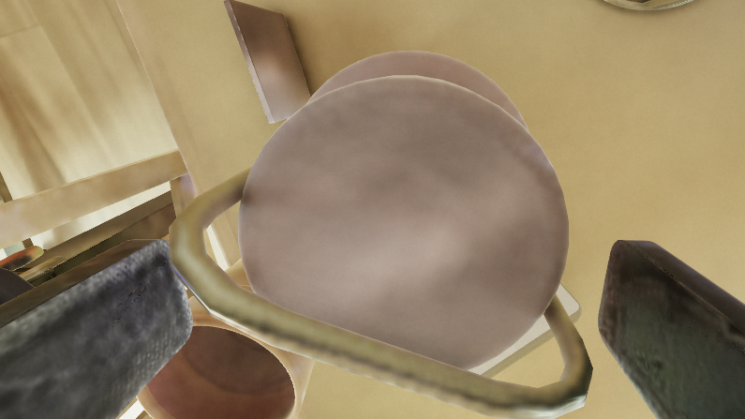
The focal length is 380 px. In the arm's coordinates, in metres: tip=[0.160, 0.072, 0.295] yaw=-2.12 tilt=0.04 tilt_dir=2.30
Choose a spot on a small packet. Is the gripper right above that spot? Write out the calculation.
Small packet: pixel (286, 81)
Spot straight below the gripper: (415, 122)
Offset right in the picture ~ -0.087 m
Offset up in the picture ~ 0.033 m
Picture right, in the arm's axes = (cos(yaw), sin(yaw)) = (cos(-2.12), sin(-2.12)) = (-0.522, -0.853)
Picture up, in the arm's axes = (-sin(yaw), cos(yaw)) = (0.853, -0.522)
Move = offset right * picture right + offset up * picture up = -0.087 * (-0.522, -0.853) + 0.033 * (0.853, -0.522) = (0.074, 0.057) m
Goal = tip + move = (0.160, 0.072) + (0.074, 0.057) = (0.234, 0.129) m
Distance to move = sqrt(0.074**2 + 0.057**2) = 0.093 m
Lined up (within 0.02 m)? 0.093 >= 0.02, so no
